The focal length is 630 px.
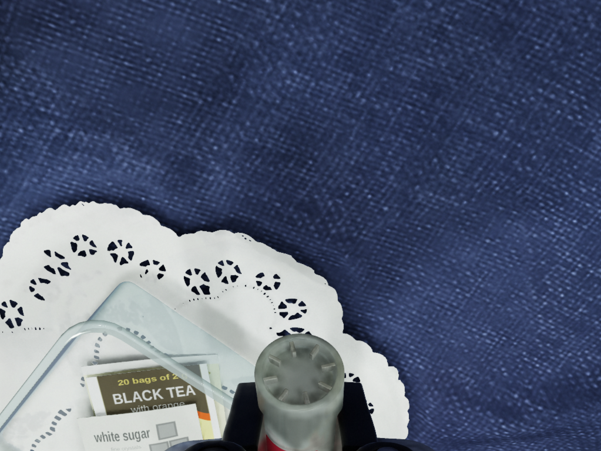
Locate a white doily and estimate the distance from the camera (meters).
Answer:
[249,326], 0.294 meters

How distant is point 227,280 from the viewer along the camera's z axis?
28.3 centimetres

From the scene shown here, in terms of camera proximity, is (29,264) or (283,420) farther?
(29,264)

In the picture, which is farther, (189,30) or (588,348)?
(588,348)

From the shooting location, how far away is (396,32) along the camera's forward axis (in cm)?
25.8

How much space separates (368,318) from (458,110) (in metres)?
0.105

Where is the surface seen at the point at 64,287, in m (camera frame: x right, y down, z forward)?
(-0.107, 0.028, 0.289)

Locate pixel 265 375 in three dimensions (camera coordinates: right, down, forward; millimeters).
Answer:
(-7, 31, 131)

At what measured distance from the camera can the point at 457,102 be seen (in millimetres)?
268

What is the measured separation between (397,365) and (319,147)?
0.116m

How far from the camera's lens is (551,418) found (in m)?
0.313

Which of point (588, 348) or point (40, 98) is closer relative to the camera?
point (40, 98)

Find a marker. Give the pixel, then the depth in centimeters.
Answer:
(295, 407), 12.3 centimeters

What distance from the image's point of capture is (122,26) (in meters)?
0.254

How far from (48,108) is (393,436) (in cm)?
21.9

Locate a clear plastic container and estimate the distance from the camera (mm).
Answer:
(157, 332), 261 mm

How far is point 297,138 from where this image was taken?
271 mm

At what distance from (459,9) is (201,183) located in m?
0.129

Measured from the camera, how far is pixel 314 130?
0.889ft

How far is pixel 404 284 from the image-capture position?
29.7 cm
